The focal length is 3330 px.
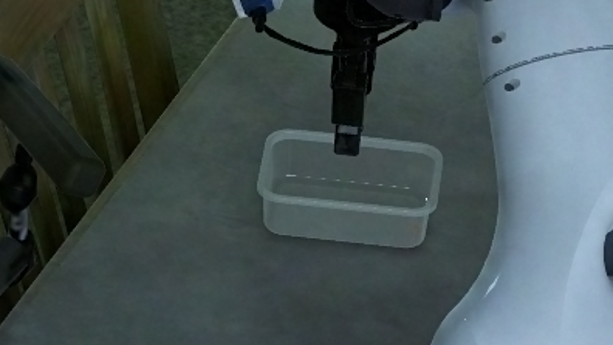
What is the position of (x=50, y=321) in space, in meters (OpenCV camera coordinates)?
(-0.210, 0.122, 2.724)

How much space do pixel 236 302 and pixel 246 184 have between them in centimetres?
16.6

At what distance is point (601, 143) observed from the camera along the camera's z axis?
2.103 meters

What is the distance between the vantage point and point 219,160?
2920 mm

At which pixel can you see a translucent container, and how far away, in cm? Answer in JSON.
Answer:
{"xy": [401, 178], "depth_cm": 289.0}

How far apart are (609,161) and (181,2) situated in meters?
2.438

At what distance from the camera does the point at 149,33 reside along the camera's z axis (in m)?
3.141

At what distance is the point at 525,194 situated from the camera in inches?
83.13

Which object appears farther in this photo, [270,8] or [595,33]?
[270,8]

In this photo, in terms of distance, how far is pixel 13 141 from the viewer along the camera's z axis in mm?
2945

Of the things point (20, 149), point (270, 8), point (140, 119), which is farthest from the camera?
point (140, 119)

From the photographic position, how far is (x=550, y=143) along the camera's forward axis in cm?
210.7

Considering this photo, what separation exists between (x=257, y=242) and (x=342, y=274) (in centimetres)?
8.2

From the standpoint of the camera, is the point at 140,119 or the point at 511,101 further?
the point at 140,119

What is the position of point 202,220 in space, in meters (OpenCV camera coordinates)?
(-0.089, 0.041, 2.847)

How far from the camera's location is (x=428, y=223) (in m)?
2.861

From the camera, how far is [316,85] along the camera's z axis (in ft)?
9.914

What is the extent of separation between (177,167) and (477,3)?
30.73 inches
